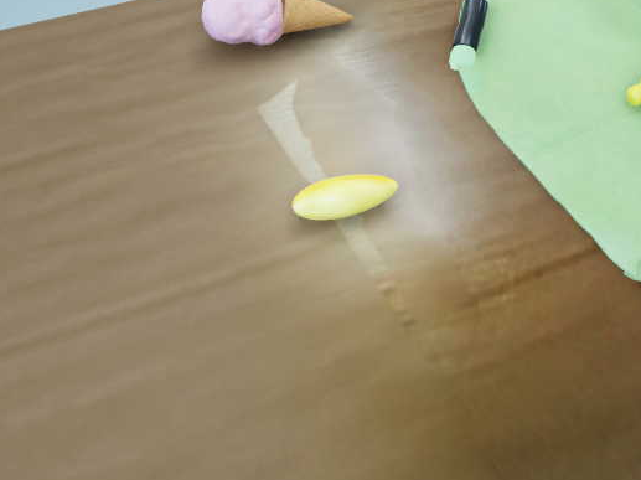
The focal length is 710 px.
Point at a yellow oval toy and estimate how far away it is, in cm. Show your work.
Position in the image: (331, 191)
Edge pixels: (292, 206), (397, 185)
Size in pixels = √((397 - 292)² + (206 - 185)²) = 107 px
Real size ≈ 5.9 cm
Depth = focal length × real size / size in pixels = 710 × 5.9 / 107 = 39.1 cm
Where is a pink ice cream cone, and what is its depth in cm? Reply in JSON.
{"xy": [270, 16], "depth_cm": 45.2}
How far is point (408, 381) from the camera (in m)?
0.341
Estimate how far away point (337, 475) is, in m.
0.316
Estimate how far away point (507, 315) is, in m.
0.362
